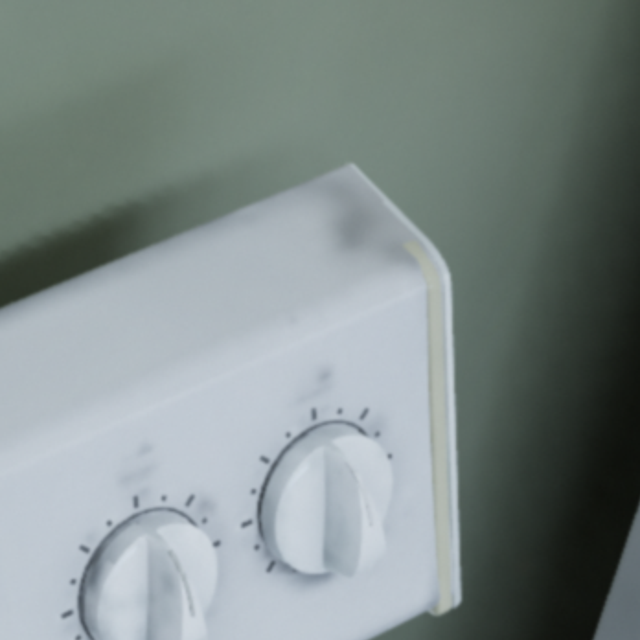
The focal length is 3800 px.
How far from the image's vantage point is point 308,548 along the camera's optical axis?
126.0cm

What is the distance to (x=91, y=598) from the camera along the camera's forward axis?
1.214 metres

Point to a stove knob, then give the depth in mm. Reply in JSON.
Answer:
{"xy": [300, 502], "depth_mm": 1250}

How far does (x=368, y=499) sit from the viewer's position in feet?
4.088

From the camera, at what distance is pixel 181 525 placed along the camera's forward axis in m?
1.221

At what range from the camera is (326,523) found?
4.128ft

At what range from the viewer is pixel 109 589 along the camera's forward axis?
3.971ft

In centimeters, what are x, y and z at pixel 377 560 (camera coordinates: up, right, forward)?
(-8.0, 1.9, 126.4)

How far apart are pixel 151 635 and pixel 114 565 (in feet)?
0.100

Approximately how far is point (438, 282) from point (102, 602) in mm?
161

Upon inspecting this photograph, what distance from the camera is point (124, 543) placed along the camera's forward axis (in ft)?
3.976

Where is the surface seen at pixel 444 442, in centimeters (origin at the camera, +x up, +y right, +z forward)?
(-4.2, 4.2, 130.0)

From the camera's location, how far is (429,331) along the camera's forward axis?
1.276m
